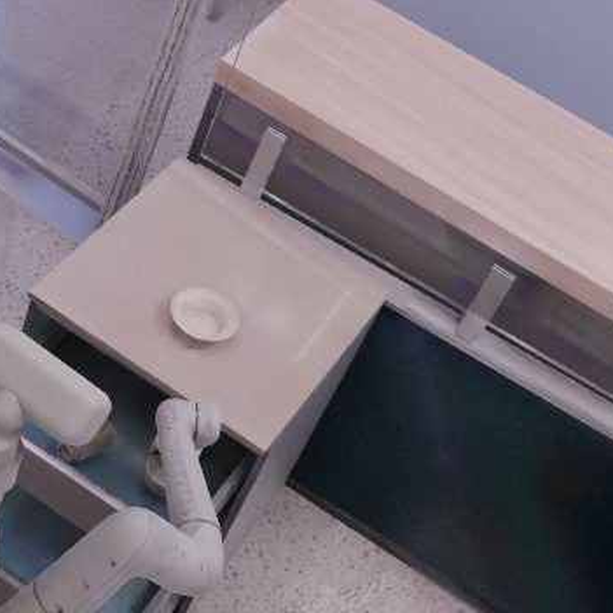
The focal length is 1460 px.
Query: Quick check: the white bowl located at (192,303) wider than 1 foot? Return a boolean.
Result: False
